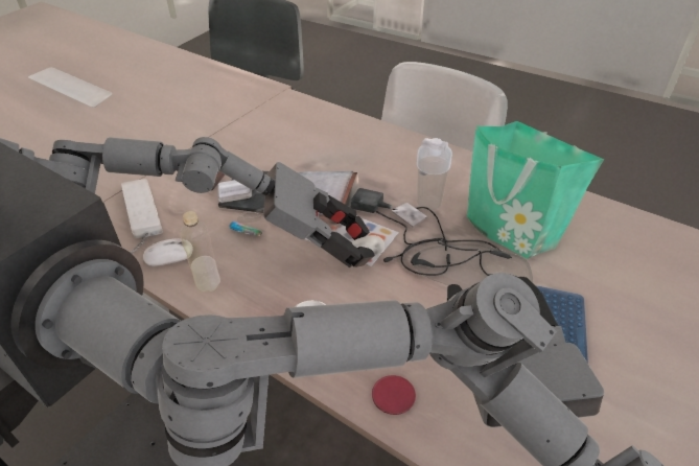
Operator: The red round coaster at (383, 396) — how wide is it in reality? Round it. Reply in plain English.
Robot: About 0.1 m, judging by the image.
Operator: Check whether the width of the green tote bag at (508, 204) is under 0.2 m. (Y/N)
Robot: N.
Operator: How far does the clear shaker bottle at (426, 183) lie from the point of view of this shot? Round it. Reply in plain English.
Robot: Looks like 1.5 m.
